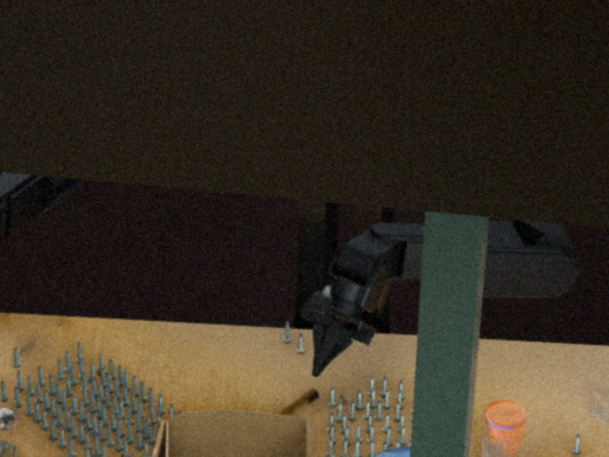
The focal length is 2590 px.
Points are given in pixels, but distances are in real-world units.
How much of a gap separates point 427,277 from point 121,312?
2565 millimetres

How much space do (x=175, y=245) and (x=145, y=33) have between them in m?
2.892

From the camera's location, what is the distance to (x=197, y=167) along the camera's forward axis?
2.585 m

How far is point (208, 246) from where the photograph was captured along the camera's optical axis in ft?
17.610

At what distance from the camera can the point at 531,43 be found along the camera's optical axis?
2.439 meters

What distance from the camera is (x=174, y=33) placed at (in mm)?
2483

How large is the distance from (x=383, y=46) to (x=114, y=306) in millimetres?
2812

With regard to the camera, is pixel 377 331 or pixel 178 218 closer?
pixel 377 331

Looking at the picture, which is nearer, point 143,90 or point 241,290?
point 143,90

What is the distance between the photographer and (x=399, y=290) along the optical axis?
5.271 metres

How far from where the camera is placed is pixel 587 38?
2.427 meters

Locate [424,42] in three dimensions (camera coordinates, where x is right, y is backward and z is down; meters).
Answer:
(0.114, -2.454, -0.176)

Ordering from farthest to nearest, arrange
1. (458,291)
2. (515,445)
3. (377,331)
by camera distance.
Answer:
1. (377,331)
2. (515,445)
3. (458,291)

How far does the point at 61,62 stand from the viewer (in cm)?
252.2

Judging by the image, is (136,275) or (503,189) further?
(136,275)

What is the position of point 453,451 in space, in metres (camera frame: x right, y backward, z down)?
(0.163, -2.840, 0.245)

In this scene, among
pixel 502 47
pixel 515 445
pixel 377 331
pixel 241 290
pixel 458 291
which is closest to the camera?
pixel 502 47

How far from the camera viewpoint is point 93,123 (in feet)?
8.418

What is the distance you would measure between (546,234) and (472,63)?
1484 mm

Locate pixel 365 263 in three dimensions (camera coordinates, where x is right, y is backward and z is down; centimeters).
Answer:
(9.0, -384.3, 5.2)

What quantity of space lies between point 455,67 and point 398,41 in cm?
6.1

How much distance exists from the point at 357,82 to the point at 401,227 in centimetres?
143.1

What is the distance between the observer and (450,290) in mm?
2694
